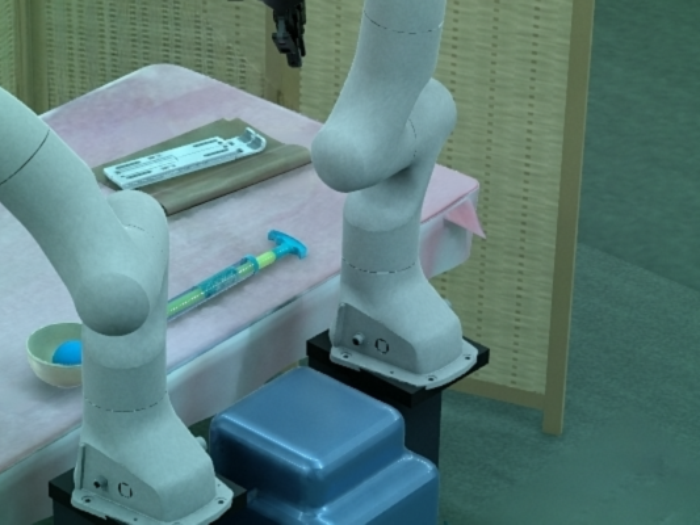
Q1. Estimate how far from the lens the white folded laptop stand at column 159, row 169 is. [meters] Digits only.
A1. 4.44

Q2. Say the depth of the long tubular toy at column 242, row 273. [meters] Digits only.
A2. 4.17

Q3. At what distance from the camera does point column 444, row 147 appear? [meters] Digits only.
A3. 4.98

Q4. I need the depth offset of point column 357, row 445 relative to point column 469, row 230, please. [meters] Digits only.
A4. -0.66

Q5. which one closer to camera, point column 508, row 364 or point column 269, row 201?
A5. point column 269, row 201

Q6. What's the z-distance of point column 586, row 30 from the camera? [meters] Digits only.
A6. 4.77

